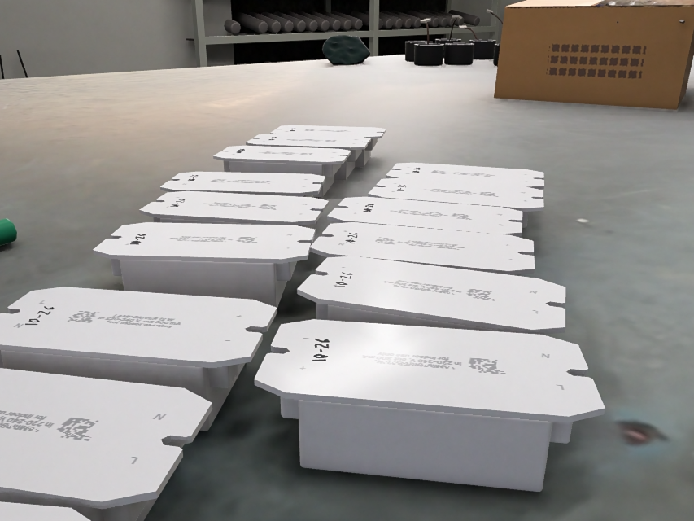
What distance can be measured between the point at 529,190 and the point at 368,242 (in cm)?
11.4

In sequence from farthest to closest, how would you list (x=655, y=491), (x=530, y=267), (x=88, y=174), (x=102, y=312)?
(x=88, y=174) > (x=530, y=267) > (x=102, y=312) > (x=655, y=491)

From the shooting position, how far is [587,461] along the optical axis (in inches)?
6.51

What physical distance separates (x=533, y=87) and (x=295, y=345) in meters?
0.706

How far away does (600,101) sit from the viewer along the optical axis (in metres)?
0.758

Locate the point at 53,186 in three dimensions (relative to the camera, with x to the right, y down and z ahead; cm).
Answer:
(-19.9, -5.0, 41.8)

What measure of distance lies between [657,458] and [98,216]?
303 millimetres

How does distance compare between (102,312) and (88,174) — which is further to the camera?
(88,174)

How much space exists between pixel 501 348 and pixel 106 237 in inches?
9.00

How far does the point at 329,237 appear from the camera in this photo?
0.255 meters

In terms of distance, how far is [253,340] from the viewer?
6.92 inches

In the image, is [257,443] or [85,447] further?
[257,443]

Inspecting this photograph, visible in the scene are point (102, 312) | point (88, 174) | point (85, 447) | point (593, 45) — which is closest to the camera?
point (85, 447)

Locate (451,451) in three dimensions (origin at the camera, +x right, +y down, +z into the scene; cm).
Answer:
(2.5, 4.6, 15.2)

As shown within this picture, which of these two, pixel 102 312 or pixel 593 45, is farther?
pixel 593 45

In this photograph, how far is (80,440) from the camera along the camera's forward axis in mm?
134

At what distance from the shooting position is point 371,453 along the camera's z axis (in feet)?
0.511

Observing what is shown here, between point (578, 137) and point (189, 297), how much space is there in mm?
472

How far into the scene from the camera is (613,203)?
1.251ft

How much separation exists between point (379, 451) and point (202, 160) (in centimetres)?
37.6

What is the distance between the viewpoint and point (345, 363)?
0.541 feet

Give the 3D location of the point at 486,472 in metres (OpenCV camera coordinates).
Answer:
(0.034, 0.051, 0.153)

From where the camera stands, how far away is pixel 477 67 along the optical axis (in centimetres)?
123.1
